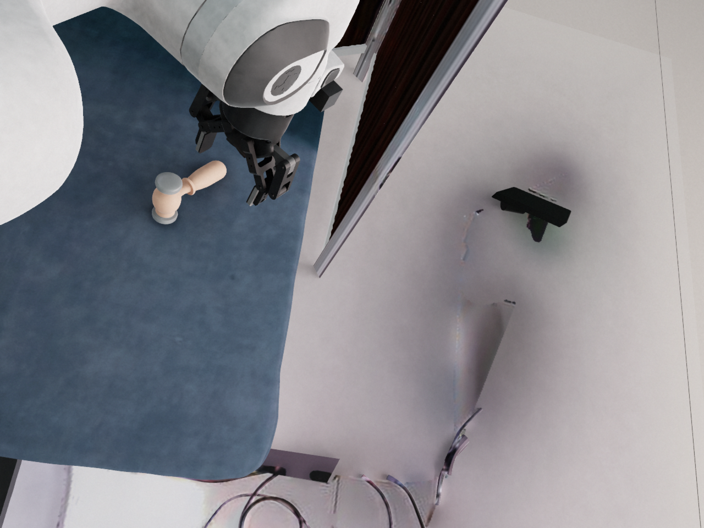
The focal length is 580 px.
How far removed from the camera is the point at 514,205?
1.724 meters

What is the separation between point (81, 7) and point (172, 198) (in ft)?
1.134

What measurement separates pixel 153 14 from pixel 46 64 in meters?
0.183

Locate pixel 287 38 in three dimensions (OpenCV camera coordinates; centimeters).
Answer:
(-4.9, -17.0, 43.8)

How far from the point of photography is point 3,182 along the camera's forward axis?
269 millimetres

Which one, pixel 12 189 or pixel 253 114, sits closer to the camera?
pixel 12 189

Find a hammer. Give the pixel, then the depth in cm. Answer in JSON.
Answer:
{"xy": [212, 170], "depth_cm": 79.6}

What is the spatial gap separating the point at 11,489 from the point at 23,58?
44.98 inches

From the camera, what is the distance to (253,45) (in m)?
0.425

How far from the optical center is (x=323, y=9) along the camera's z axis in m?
0.469

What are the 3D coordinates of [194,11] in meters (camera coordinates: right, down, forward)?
(-0.115, -0.185, 0.426)

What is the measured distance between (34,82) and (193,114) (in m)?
0.421

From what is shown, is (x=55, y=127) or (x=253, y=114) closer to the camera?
(x=55, y=127)

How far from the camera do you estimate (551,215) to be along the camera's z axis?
1.713 m

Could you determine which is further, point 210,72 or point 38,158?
point 210,72

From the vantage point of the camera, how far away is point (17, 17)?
0.286m

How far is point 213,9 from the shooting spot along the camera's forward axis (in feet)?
1.389

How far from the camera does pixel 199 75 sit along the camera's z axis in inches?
17.94
